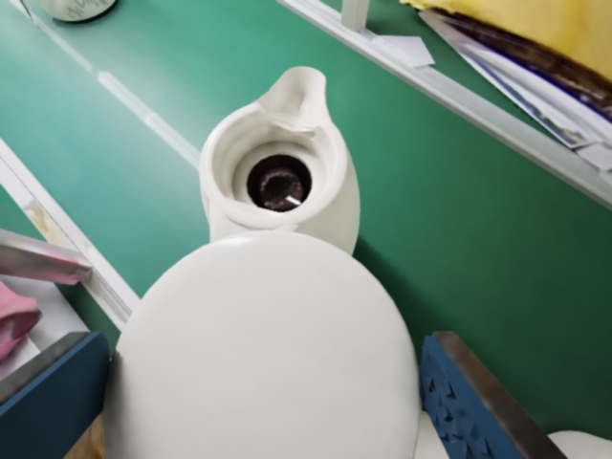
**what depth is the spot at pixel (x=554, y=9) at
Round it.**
Around 37 centimeters.

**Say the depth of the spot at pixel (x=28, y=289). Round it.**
About 31 centimeters from the camera.

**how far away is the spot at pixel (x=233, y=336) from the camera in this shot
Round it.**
It's about 7 centimeters away.

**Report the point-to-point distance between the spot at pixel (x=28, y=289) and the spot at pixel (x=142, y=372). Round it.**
That's roughly 36 centimeters.

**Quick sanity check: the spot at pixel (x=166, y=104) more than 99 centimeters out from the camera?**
no

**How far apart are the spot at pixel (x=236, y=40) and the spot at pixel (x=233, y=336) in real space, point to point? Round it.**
Close to 56 centimeters.

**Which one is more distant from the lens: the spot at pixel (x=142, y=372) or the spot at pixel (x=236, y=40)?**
That would be the spot at pixel (x=236, y=40).

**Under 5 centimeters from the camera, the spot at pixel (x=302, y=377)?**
no

